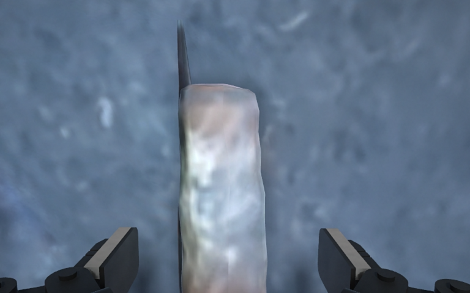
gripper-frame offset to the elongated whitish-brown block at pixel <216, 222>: 6 mm left, then 3 mm up, then 18 mm forward
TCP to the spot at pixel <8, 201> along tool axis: 40 mm
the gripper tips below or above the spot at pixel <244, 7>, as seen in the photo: below
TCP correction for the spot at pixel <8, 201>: 125 mm left, then 8 mm up
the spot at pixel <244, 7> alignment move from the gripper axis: 8 mm right, then 112 mm up
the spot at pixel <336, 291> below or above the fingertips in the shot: below
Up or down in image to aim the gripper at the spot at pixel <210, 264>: down
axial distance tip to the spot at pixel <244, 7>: 37 mm
